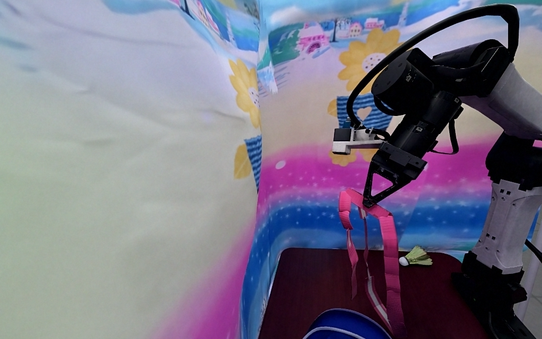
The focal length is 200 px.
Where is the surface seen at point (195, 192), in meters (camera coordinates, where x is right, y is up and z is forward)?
(-0.082, -0.025, 0.212)

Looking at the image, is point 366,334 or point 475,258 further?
point 475,258

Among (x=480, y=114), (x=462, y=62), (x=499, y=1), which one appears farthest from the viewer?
(x=480, y=114)

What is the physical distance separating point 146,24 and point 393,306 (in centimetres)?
53.4

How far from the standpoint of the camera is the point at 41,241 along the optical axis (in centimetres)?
10.1

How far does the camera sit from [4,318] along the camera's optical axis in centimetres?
8.6

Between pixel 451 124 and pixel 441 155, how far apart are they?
281 millimetres

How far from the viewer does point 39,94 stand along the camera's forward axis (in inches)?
4.19

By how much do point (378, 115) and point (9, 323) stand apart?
0.655 metres

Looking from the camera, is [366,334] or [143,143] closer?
[143,143]

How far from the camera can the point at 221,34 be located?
31.6 cm

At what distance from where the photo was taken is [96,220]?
126 mm

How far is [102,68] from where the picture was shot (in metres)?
0.138

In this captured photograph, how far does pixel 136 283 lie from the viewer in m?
0.146

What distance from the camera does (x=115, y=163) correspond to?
14.1cm

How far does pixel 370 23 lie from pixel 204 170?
1.668 feet

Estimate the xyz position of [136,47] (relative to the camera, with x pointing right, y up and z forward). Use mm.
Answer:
(-111, 101, 162)
